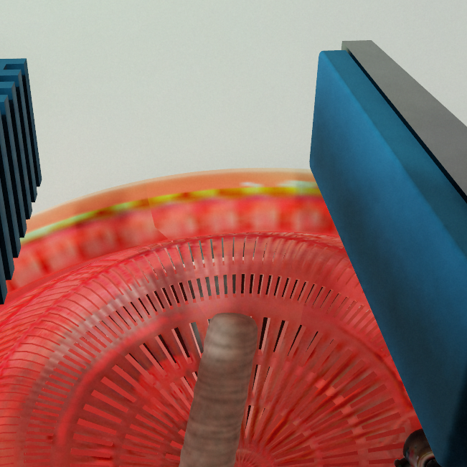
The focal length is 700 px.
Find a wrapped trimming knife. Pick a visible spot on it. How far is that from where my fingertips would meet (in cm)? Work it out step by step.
Where the fingertips would meet: pixel (172, 113), depth: about 8.7 cm
Wrapped trimming knife: pixel (216, 367), depth: about 21.6 cm
Forward = object depth - fingertip depth = 21.6 - 8.7 = 12.9 cm
Right of the fingertips: about 1.3 cm
Down from the fingertips: about 6.1 cm
Total distance = sqrt(forward^2 + right^2 + down^2) = sqrt(12.9^2 + 1.3^2 + 6.1^2) = 14.3 cm
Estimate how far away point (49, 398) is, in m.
0.233
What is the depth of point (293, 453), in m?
0.240
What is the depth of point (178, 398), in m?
0.233
